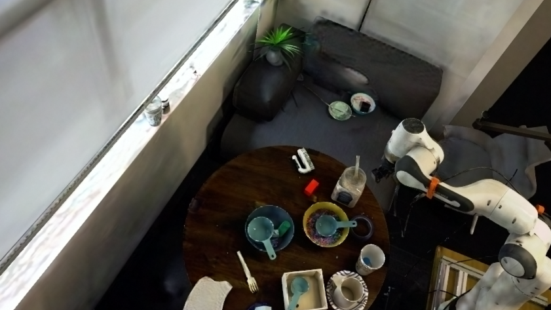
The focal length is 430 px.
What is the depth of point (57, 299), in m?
1.707
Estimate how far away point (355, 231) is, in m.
1.675
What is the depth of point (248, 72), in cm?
257.4
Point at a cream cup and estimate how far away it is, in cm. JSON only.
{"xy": [354, 290], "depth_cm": 151.3}
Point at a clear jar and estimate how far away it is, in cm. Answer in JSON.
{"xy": [343, 187], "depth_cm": 163.5}
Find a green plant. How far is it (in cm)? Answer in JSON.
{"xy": [274, 56], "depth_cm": 261.1}
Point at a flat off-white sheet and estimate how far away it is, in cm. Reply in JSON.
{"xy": [211, 301], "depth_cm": 140.8}
